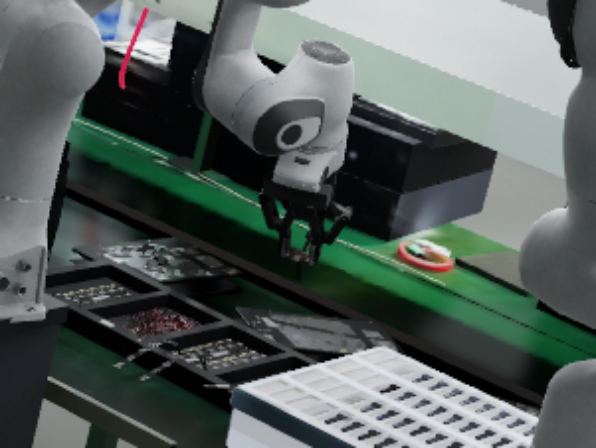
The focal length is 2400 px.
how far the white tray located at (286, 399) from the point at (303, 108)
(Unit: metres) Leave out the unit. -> 0.41
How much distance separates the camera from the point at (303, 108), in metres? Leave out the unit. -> 3.16
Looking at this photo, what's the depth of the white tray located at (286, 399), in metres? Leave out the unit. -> 2.97
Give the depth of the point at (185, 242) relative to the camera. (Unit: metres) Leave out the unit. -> 3.80
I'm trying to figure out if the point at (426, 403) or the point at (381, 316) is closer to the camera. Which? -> point at (426, 403)
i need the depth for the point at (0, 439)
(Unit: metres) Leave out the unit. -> 2.99
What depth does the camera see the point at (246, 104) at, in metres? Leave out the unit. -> 3.16
